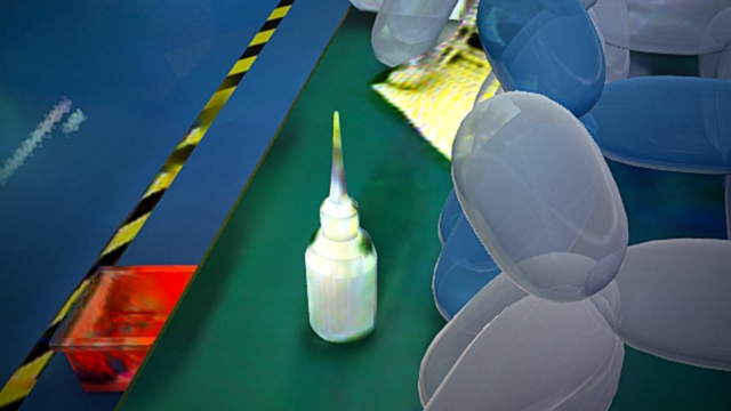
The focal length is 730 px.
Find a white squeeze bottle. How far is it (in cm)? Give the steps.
Pixel: (344, 255)
Opposite edges: (306, 272), (376, 272)
Size in the image = 376 - 306 = 70 px
Real size ~ 3.3 cm
Distance = focal length * real size / size in the image = 730 * 3.3 / 70 = 34.4 cm
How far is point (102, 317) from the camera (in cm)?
135.4
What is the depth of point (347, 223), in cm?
32.5
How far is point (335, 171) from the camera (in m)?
0.315
